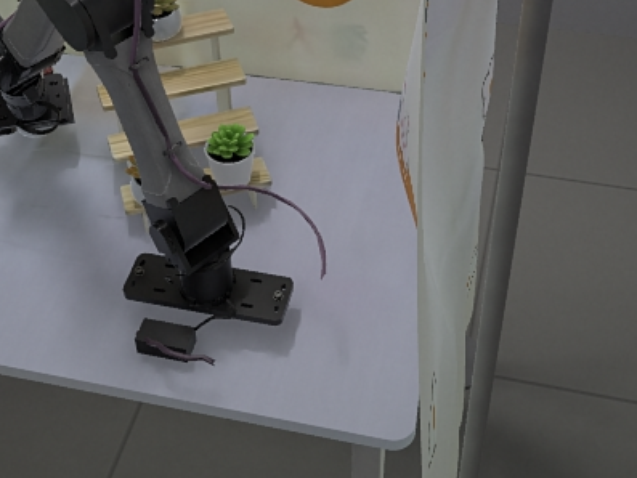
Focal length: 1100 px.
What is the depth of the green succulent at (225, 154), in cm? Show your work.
Actual size: about 6.2 cm
Edges: (205, 154), (253, 154)
Size in pixels = 253 - 205 = 48 px
Distance from the camera = focal length * actual size / size in pixels = 1100 * 6.2 / 48 = 142.1 cm
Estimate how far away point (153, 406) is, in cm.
215.1
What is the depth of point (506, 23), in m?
3.021
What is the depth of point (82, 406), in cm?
215.9
